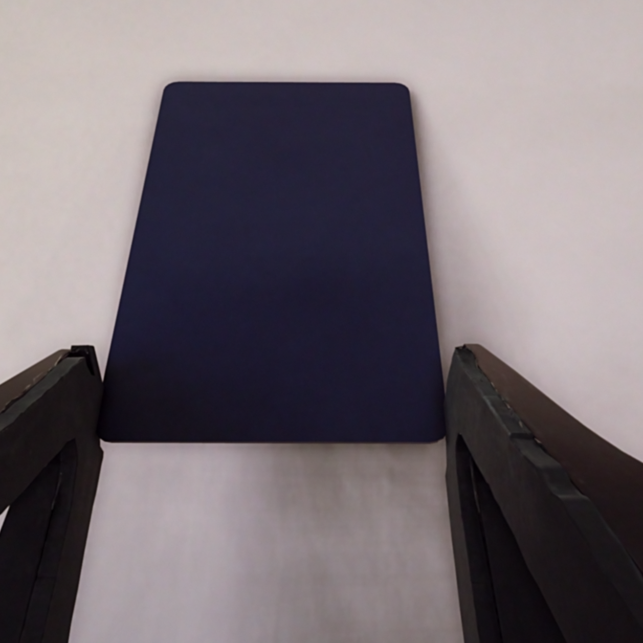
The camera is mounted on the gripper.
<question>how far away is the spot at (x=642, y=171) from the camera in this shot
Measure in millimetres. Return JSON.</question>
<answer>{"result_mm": 146}</answer>
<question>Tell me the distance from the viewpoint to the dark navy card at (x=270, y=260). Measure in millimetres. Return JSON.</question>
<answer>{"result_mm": 120}</answer>
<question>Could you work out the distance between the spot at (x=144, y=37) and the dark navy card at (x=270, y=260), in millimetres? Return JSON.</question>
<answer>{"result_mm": 72}</answer>
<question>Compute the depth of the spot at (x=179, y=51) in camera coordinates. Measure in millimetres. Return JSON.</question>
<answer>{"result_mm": 154}</answer>
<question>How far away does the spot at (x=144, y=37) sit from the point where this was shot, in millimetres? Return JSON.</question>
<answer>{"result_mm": 155}</answer>
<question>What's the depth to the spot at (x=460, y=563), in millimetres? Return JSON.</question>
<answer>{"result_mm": 93}</answer>
